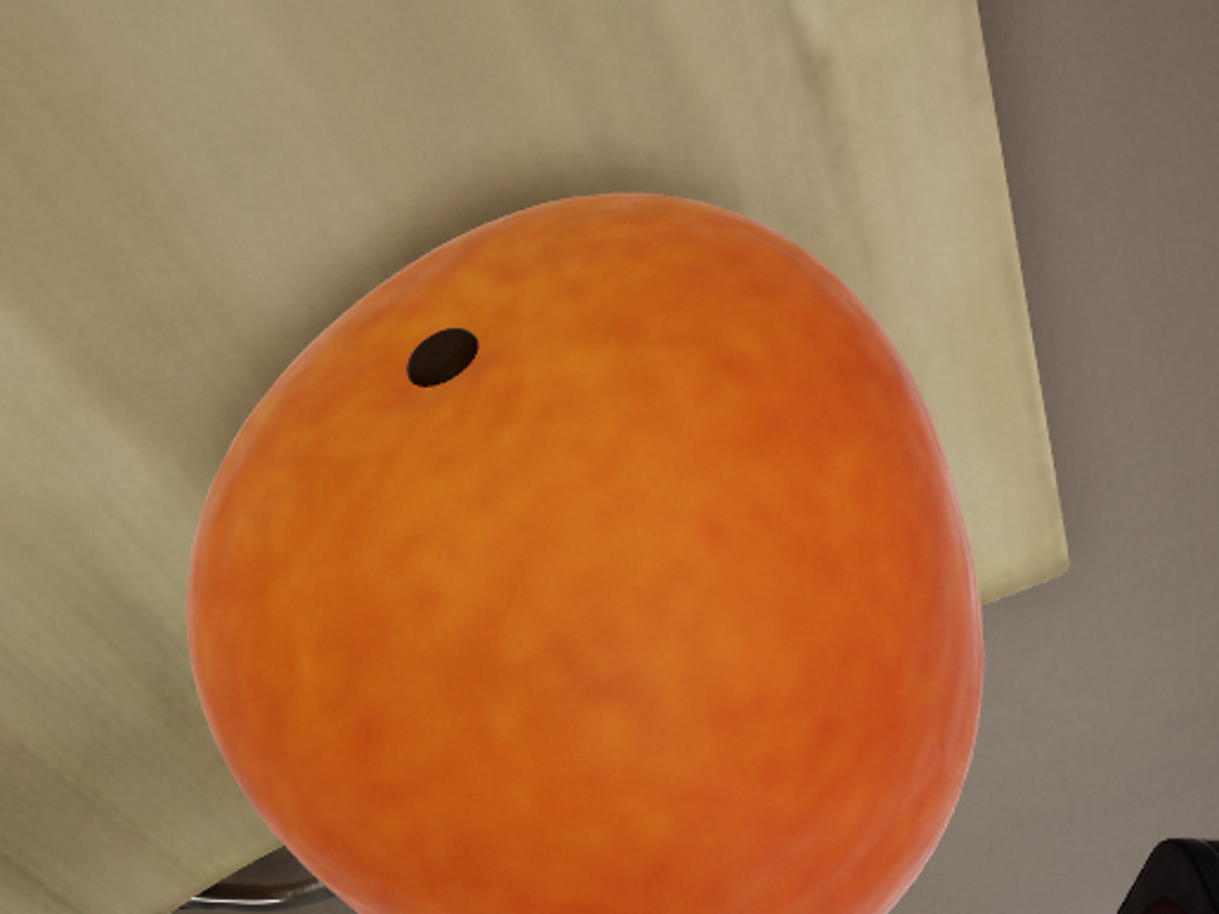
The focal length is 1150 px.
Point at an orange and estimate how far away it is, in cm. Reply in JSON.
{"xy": [691, 641], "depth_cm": 7.7}
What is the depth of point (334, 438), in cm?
9.1
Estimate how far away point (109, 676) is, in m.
0.164
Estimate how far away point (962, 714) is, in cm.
9.7
